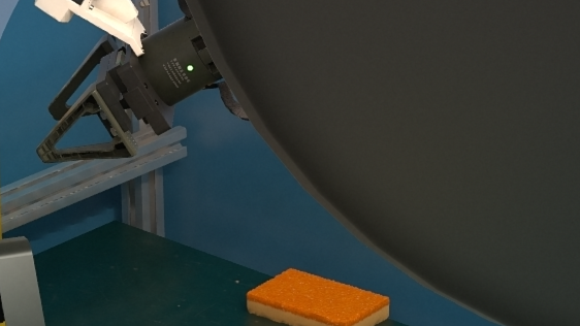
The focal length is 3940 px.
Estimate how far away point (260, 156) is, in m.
3.724
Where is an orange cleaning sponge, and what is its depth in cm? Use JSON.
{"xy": [275, 296], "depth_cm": 359.5}
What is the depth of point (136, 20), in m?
3.103
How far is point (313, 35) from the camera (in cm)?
176.7
